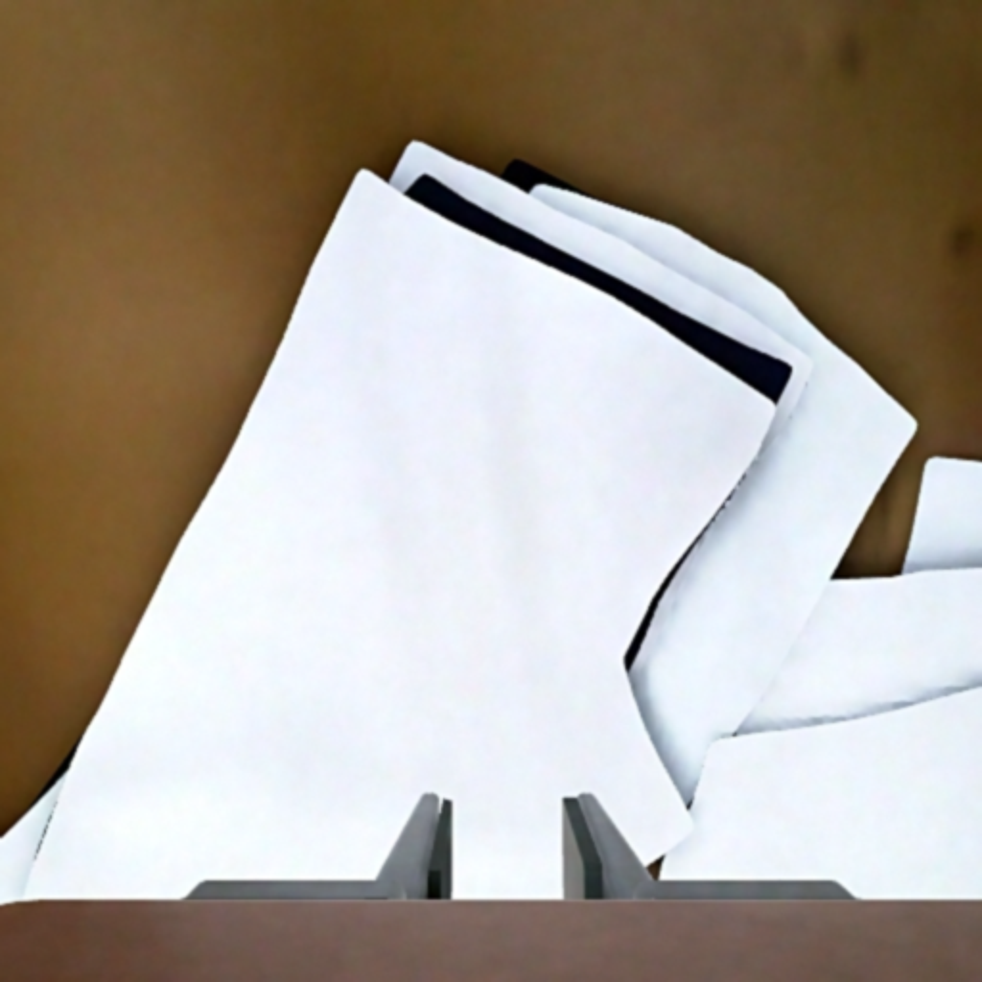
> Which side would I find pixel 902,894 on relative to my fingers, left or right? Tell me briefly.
That's right.
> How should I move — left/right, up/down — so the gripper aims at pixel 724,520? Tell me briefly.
Go 0.062 m right and 0.072 m up.
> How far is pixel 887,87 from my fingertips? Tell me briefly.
I estimate 0.204 m.
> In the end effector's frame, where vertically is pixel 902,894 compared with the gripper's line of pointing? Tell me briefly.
I'd say 0.040 m down.
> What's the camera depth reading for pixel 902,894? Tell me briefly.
About 0.261 m.
